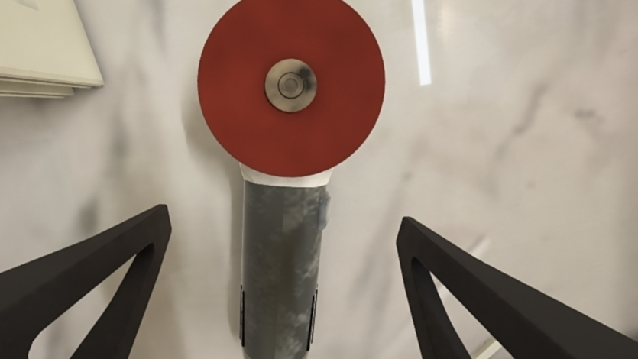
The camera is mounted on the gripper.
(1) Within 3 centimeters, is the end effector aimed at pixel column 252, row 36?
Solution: nope
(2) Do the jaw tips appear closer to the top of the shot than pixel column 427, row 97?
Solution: Nope.
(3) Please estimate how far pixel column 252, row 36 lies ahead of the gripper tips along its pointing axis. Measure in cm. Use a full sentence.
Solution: The forward offset of pixel column 252, row 36 from the gripper's fingertips along the approach axis is 7.4 centimeters.
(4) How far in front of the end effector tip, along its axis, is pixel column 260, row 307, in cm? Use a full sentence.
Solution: The forward offset of pixel column 260, row 307 from the gripper's fingertips along the approach axis is 4.3 centimeters.
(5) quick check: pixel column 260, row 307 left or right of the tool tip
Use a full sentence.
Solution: In this image, pixel column 260, row 307 sits on the gripper's left.
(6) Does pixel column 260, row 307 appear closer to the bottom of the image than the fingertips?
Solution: Yep.
